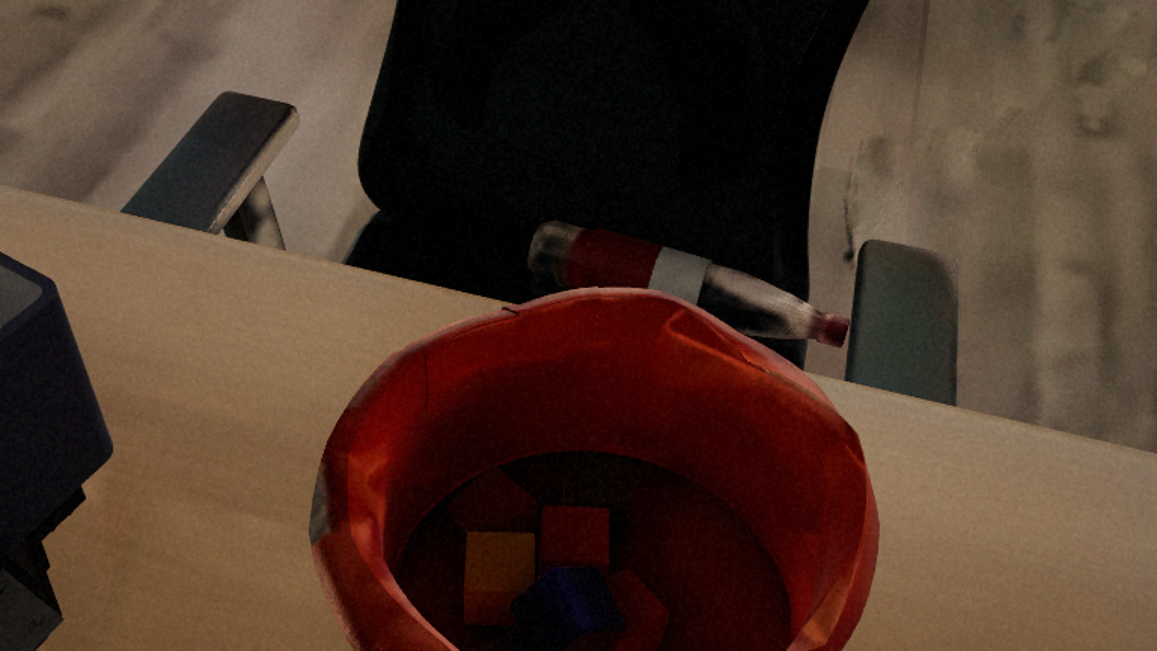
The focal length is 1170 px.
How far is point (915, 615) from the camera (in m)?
0.627
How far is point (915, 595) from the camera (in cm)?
63.5
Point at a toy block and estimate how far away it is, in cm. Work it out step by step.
Position in the image: (540, 611)
Opposite edges: (521, 635), (610, 592)
Apparent size = sqrt((610 - 521)^2 + (635 - 592)^2) = 99 px
Real size: about 3.8 cm
Depth = focal length * real size / apparent size = 1170 * 3.8 / 99 = 44.9 cm
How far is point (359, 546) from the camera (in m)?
0.399
